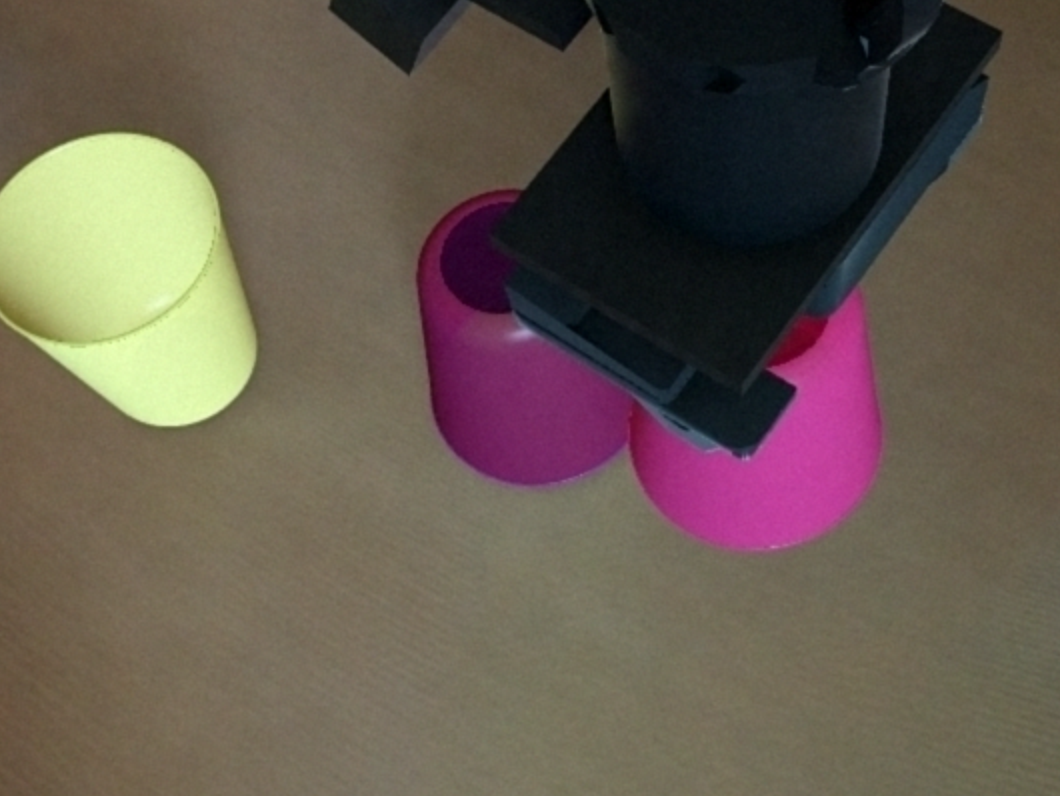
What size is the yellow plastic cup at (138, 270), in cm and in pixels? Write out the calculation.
Physical size: about 9.7 cm
Edges: (14, 176), (255, 359)
Size in pixels = sqrt((255 - 14)^2 + (359 - 176)^2) = 303 px
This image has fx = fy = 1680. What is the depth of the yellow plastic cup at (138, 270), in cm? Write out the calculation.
Depth = focal length * physical size / size in pixels = 1680 * 9.7 / 303 = 53.8 cm
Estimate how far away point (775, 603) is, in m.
0.54
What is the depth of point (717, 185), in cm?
33.1
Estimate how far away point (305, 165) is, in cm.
62.6
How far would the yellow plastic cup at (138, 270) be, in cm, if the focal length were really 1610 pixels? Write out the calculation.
Depth = focal length * physical size / size in pixels = 1610 * 9.7 / 303 = 51.5 cm
